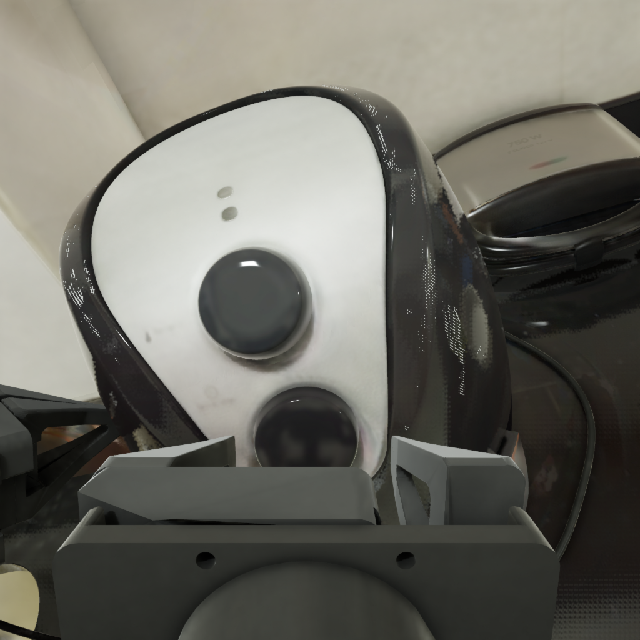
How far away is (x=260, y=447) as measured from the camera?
210 mm

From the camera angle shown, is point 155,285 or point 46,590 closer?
point 155,285

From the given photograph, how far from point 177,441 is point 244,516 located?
0.415ft

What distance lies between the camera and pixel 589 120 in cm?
59.4

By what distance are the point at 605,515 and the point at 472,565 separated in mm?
346

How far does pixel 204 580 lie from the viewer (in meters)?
0.101

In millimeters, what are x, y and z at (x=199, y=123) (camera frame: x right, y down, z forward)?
(-73, -120, 305)

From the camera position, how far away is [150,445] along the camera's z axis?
0.237m

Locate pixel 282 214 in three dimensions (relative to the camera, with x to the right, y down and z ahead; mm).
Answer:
(-17, -46, 219)

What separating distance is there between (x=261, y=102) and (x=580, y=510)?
0.372m

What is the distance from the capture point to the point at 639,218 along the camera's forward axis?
1.641 feet

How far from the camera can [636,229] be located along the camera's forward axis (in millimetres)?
518

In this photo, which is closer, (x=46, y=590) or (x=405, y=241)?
(x=405, y=241)

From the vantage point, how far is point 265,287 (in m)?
0.196

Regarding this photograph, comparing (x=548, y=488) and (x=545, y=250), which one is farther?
(x=545, y=250)

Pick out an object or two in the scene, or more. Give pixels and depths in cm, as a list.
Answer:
- dark cord [585, 469]: 39.9 cm

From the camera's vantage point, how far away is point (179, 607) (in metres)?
0.102

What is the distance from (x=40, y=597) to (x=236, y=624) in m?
0.525
